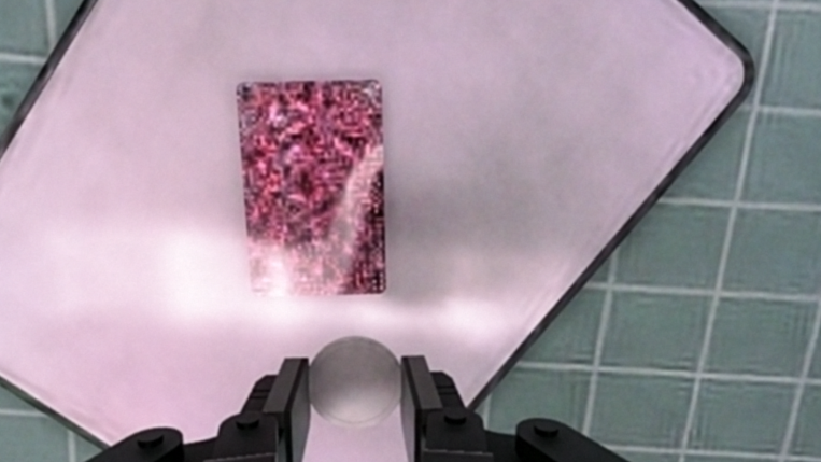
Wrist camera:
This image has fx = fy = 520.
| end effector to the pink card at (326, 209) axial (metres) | 0.073 |
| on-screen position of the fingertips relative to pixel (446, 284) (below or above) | below |
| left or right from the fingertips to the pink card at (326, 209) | left |
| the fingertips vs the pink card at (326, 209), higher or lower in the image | lower |
